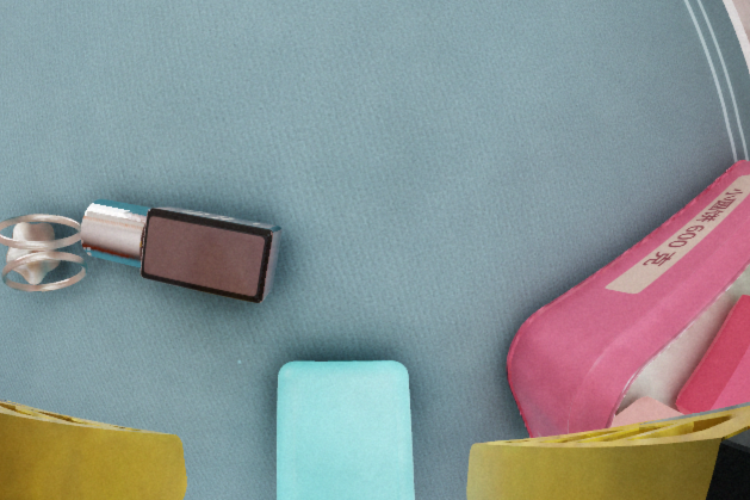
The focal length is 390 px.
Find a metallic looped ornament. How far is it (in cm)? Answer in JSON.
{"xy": [26, 245], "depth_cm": 8.1}
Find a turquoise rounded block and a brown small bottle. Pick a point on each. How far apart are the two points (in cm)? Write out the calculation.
Turquoise rounded block: pixel (341, 462), depth ~ 9.8 cm
Brown small bottle: pixel (183, 238), depth ~ 9.5 cm
Offset across the image ~ 7.4 cm
Depth offset = 9.8 - 9.5 = 0.3 cm
Distance = sqrt(offset across the image**2 + depth offset**2) = sqrt(7.4**2 + 0.3**2) = 7.4 cm
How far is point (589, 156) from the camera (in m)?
0.122
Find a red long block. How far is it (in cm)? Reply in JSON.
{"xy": [712, 388], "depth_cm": 11.1}
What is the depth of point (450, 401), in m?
0.128
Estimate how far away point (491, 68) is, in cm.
11.5
